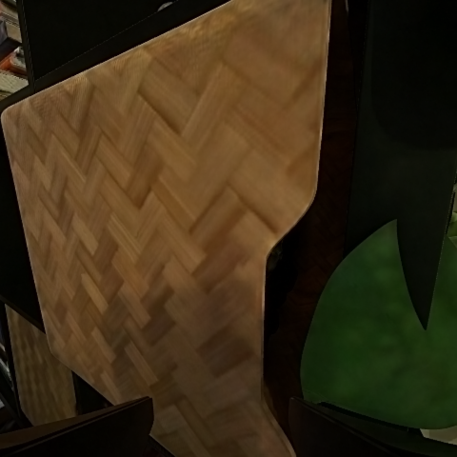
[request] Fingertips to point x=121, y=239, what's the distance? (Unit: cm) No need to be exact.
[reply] 12 cm.
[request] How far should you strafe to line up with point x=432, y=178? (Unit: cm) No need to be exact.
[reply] Right by 9 cm.
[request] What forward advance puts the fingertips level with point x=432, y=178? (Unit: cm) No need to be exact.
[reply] 2 cm.
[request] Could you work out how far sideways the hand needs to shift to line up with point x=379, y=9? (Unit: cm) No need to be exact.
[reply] Right by 7 cm.
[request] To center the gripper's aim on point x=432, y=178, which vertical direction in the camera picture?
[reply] Up.
